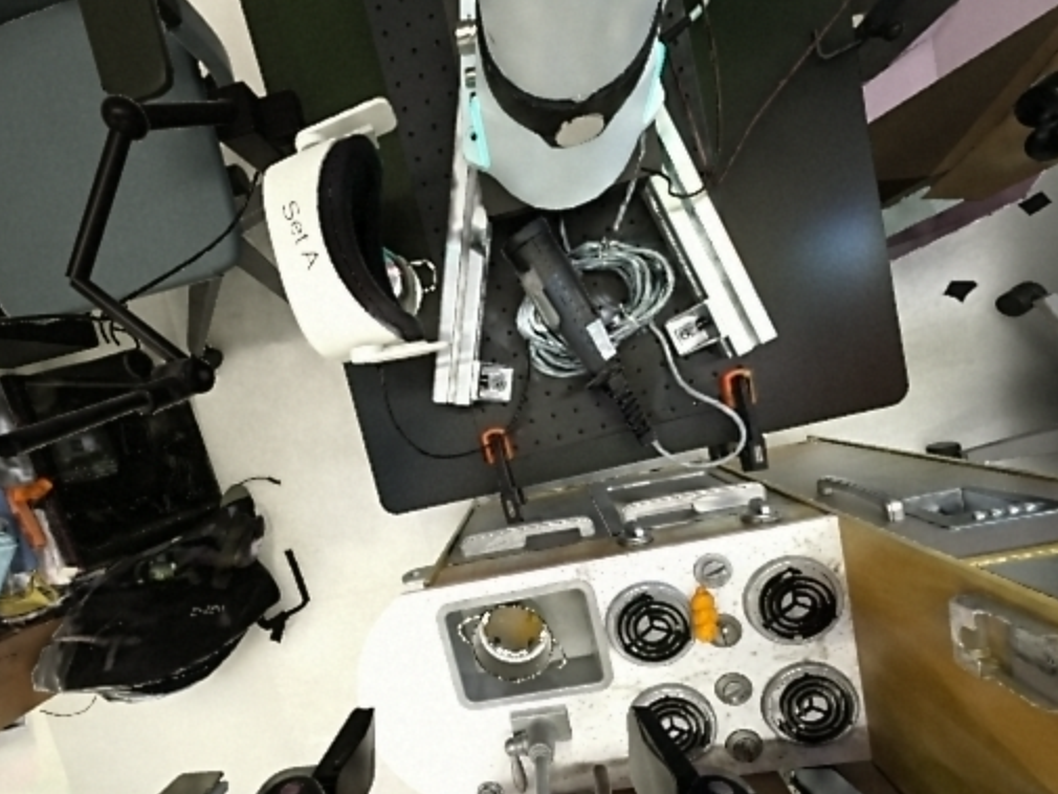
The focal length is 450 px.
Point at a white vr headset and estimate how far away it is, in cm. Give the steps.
Location: (336, 168)
Edge pixels: (319, 123), (378, 362)
Apparent size = √((378 − 319)² + (362 − 123)²) = 246 px
Physical size ≈ 20.5 cm
Distance = focal length × physical size / apparent size = 450 × 20.5 / 246 = 37.5 cm
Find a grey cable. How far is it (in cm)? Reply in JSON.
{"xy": [585, 254], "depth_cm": 45.7}
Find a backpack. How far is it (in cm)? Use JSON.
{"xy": [162, 652], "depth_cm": 101.6}
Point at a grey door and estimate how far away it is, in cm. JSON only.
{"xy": [971, 503], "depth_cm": 62.6}
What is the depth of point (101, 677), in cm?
95.1
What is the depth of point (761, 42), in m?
0.448
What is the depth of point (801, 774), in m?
0.095
